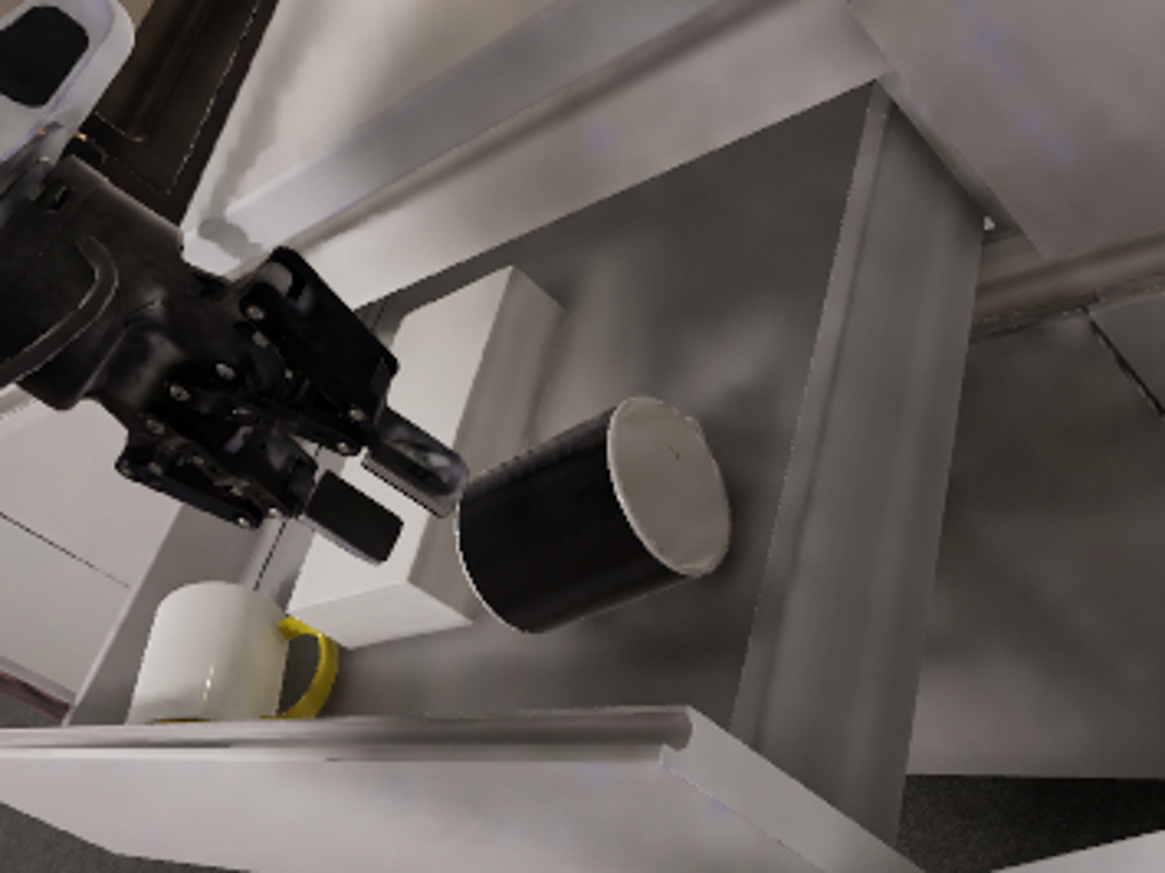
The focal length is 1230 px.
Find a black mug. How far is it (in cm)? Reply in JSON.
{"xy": [638, 480], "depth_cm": 57.6}
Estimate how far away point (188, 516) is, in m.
0.844
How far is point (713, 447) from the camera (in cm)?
58.4
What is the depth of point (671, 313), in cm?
67.6
